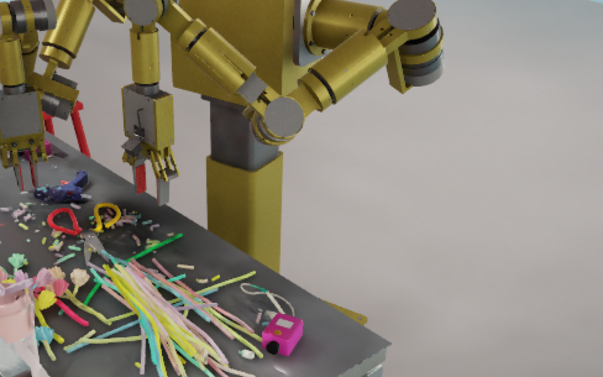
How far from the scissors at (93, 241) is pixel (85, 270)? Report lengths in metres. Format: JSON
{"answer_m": 0.09}

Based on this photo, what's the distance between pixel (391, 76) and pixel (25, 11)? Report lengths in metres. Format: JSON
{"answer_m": 0.71}

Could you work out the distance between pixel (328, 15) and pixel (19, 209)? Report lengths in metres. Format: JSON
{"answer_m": 0.77}

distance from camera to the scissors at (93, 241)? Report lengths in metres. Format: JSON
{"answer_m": 1.59}

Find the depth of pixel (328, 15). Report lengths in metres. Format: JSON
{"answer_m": 1.60}

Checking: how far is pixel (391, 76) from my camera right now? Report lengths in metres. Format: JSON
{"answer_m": 1.60}

